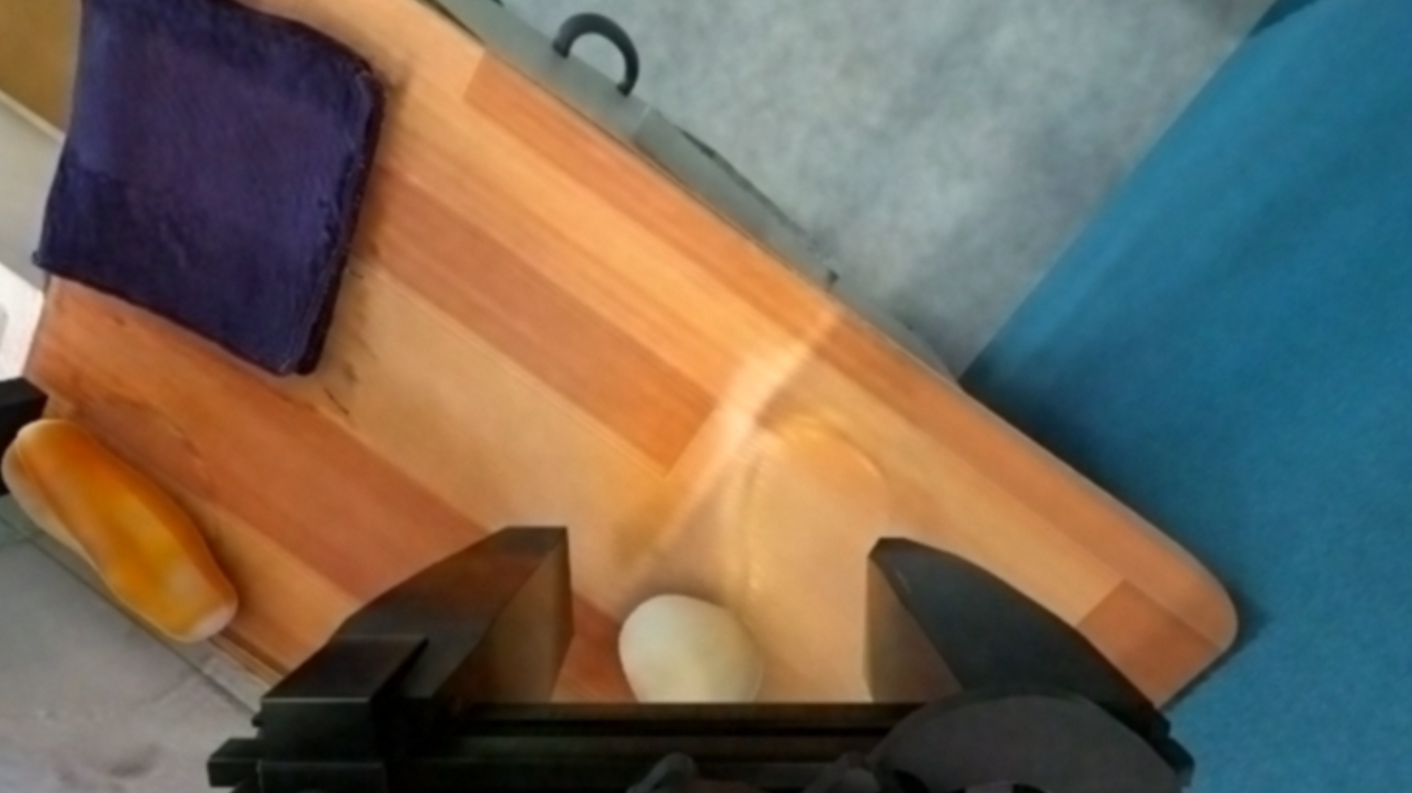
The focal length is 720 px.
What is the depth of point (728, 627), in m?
0.226
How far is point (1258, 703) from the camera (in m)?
0.207
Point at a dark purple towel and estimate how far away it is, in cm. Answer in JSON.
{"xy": [186, 122], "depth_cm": 22.8}
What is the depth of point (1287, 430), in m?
0.267
